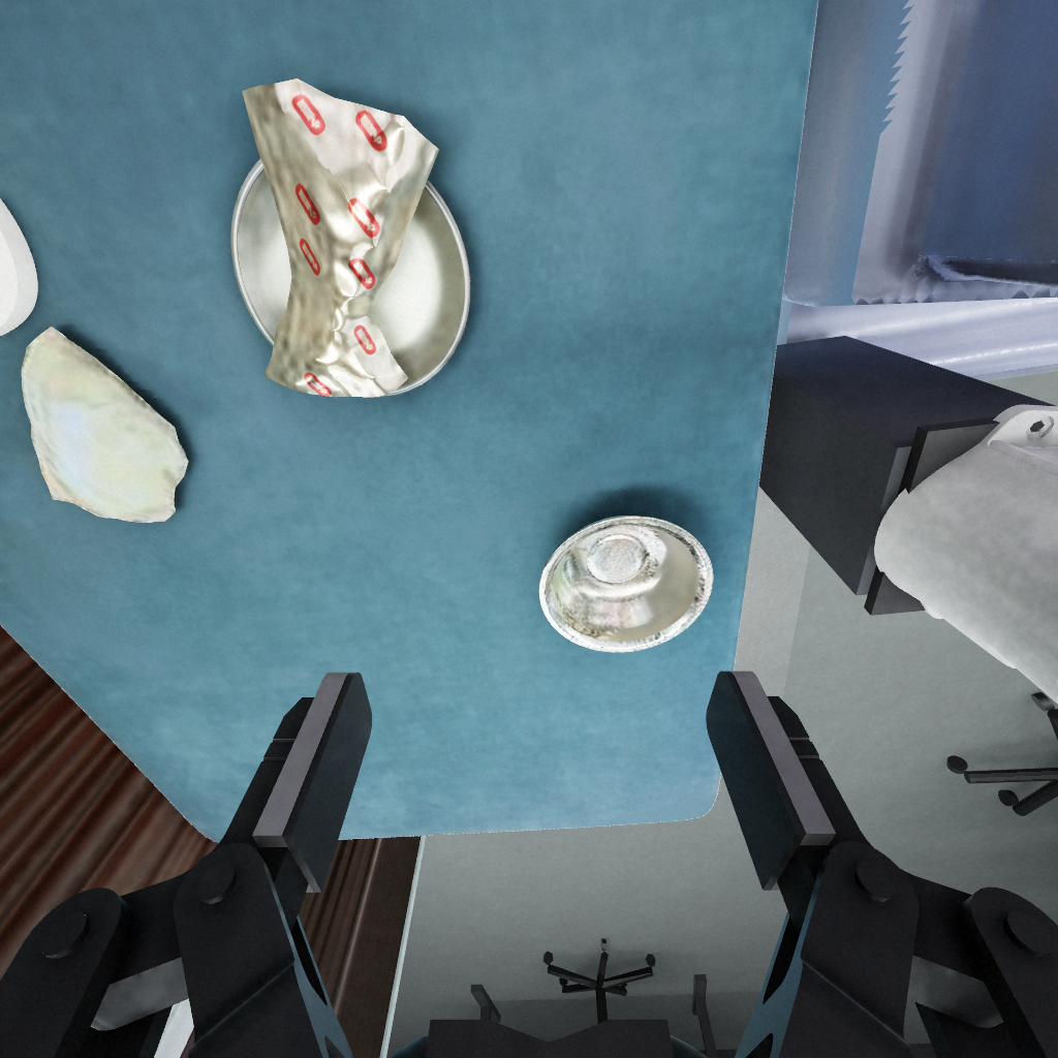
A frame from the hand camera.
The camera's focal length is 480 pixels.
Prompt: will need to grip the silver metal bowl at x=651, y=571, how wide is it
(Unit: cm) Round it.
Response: 13 cm

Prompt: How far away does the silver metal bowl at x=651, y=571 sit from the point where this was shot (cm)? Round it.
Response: 40 cm

